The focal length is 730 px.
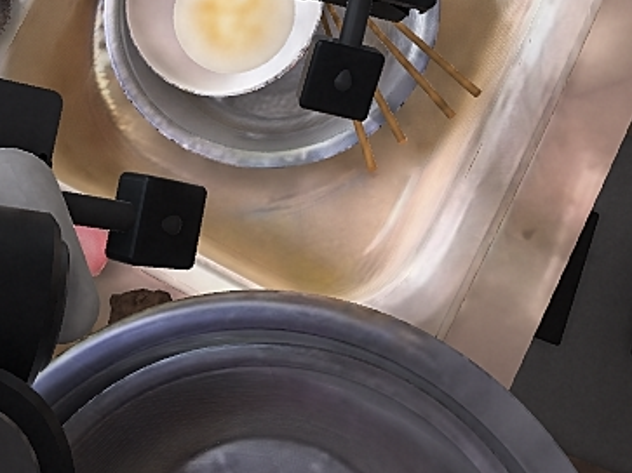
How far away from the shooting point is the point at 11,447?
0.556 feet

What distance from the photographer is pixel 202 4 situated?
606 mm

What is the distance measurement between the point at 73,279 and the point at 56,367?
0.563ft

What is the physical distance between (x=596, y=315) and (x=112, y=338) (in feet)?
2.876

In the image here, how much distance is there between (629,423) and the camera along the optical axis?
1097 mm

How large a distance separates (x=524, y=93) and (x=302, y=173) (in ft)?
0.676

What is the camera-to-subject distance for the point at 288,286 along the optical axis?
0.603m

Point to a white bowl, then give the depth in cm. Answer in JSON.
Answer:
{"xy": [208, 25], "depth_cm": 60.5}

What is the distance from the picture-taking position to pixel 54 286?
0.210m

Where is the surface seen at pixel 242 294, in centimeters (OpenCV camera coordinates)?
(-3.9, 2.8, 38.2)

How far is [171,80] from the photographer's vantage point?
0.561 meters

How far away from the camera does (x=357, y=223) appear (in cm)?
63.1

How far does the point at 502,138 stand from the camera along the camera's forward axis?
501 mm

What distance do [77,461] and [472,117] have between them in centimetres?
34.7

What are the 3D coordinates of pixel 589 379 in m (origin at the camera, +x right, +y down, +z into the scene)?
(0.373, 0.191, 1.100)
